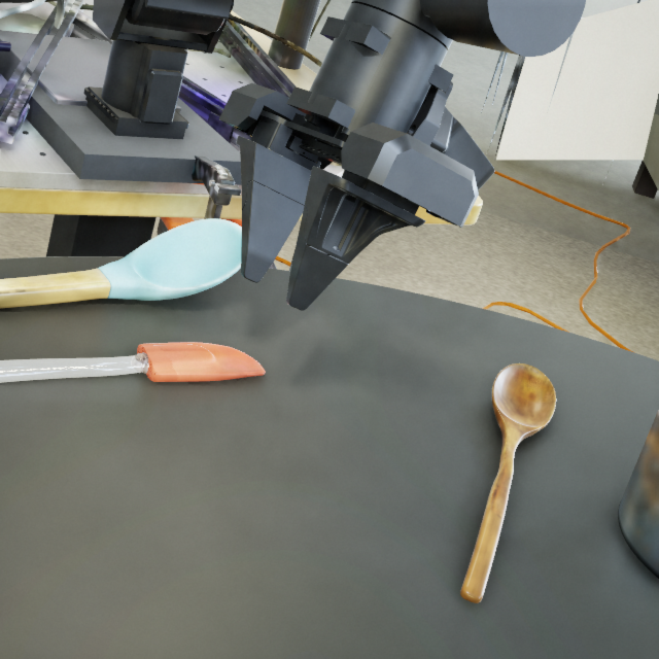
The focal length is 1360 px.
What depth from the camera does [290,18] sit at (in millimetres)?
1425

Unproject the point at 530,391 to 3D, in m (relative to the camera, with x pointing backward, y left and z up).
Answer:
(-0.828, -0.123, -0.038)

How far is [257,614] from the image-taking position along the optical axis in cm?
58.5

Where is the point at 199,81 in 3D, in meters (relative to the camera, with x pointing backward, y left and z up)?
(-1.278, 0.123, 0.233)

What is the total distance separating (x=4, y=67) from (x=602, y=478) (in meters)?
0.637

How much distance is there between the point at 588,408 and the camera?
853 mm

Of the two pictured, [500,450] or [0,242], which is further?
[0,242]

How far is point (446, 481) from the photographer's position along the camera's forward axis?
0.726 meters

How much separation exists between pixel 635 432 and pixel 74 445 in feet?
1.187

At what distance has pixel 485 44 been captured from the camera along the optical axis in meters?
0.651

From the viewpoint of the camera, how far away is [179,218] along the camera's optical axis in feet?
3.517

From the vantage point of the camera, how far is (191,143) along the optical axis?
1.060 metres

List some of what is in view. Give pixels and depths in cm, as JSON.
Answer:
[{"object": "red orange spatula", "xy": [184, 354], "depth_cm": 75.2}, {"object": "teal utensil", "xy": [208, 241], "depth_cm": 84.4}, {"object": "small brown wooden spoon", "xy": [512, 395], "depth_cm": 82.0}]

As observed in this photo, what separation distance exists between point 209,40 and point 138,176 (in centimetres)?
12.0

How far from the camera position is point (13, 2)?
4.244 feet

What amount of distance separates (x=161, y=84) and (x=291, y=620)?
545mm

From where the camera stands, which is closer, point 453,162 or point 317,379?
point 453,162

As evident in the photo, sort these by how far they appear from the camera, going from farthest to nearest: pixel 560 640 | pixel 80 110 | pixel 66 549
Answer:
pixel 80 110 → pixel 560 640 → pixel 66 549
